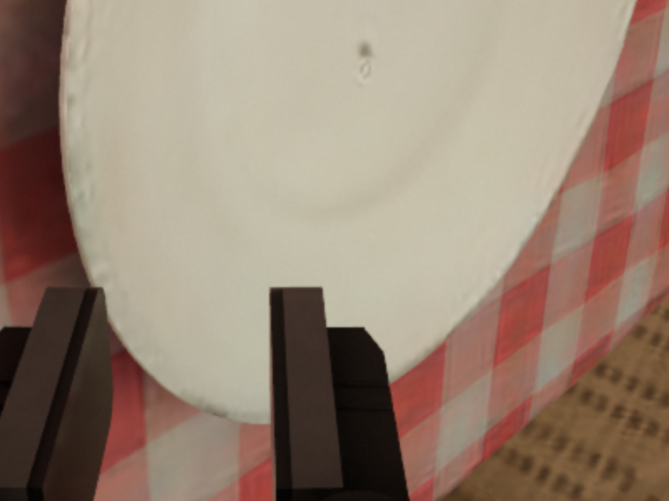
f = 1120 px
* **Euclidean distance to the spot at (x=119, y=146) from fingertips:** 7cm.
